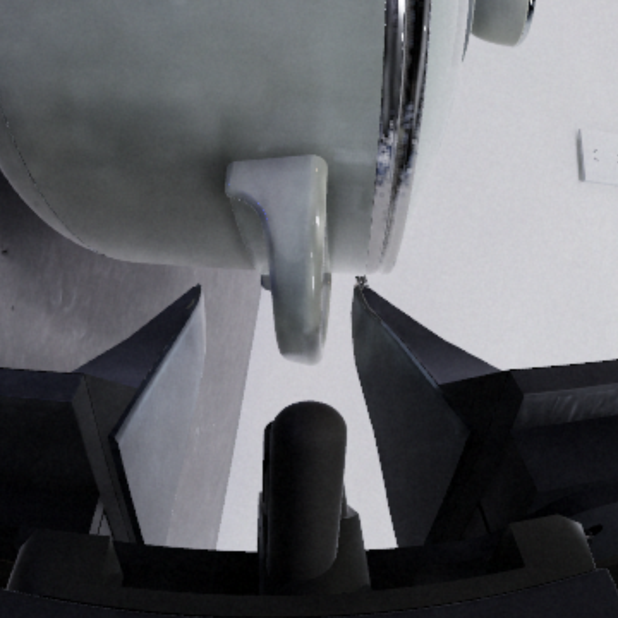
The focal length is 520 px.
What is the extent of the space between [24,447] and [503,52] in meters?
0.876

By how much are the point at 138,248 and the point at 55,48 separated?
77 mm

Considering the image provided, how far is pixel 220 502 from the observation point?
2.053 feet

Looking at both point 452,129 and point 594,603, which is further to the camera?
point 452,129

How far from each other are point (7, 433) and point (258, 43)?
85mm

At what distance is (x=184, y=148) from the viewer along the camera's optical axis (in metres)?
0.116

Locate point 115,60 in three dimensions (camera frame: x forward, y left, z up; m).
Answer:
(0.099, 0.042, 0.054)

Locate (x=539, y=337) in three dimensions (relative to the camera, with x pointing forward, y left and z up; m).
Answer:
(0.662, -0.311, -0.046)

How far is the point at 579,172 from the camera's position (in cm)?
69.4

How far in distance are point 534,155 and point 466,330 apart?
0.282m

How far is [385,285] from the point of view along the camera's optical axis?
0.690 m

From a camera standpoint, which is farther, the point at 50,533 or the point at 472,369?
the point at 472,369

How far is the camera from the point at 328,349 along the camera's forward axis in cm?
68.2

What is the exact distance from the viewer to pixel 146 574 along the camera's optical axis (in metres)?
0.053

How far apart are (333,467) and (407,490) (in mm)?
66

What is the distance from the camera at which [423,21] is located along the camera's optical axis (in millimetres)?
91

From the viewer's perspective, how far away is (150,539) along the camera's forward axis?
8.7 centimetres

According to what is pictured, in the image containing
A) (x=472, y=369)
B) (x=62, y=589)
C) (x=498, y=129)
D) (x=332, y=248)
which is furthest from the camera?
(x=498, y=129)

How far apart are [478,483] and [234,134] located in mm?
87

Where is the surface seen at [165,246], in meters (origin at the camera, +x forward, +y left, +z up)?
(0.159, 0.045, 0.019)

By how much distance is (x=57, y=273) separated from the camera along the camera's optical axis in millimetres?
212

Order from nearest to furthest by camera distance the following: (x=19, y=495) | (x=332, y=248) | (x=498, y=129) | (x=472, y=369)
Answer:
(x=19, y=495) → (x=472, y=369) → (x=332, y=248) → (x=498, y=129)

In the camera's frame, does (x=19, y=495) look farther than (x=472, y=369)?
No
